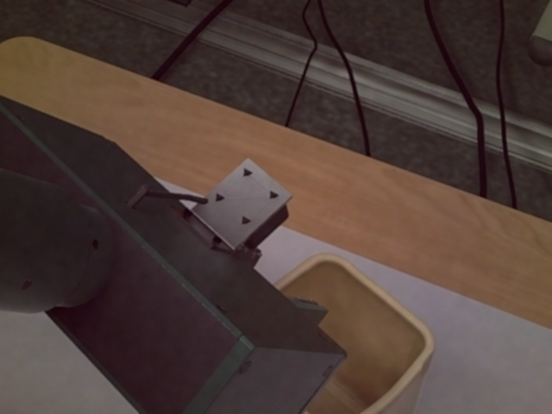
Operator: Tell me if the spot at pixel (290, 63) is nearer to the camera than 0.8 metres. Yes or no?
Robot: no
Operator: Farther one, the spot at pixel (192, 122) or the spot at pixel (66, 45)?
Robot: That's the spot at pixel (66, 45).
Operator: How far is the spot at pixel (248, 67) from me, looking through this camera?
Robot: The depth is 1.6 metres.
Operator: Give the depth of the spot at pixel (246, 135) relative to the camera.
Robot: It's about 0.7 metres away.
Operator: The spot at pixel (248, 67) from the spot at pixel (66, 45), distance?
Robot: ~0.3 metres
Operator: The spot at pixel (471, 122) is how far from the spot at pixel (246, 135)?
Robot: ~0.9 metres
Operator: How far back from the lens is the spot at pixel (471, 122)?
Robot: The spot at pixel (471, 122) sits about 1.6 metres away.
